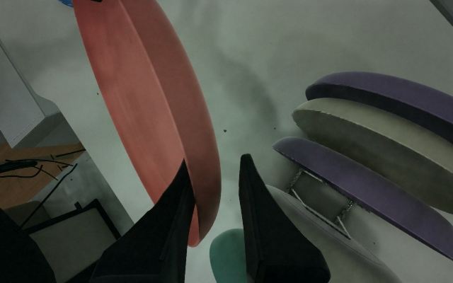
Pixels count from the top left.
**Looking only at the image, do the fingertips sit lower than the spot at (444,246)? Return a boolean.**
False.

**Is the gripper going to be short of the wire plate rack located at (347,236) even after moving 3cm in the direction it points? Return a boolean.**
True

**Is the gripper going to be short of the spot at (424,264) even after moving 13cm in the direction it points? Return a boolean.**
False

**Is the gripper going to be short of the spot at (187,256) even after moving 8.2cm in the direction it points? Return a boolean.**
True

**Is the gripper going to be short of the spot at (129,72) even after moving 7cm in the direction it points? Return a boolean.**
True

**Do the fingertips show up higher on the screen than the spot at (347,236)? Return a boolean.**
True.

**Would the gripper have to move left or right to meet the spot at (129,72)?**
Left.

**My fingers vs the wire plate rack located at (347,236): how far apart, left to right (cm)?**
Right 13.8cm.

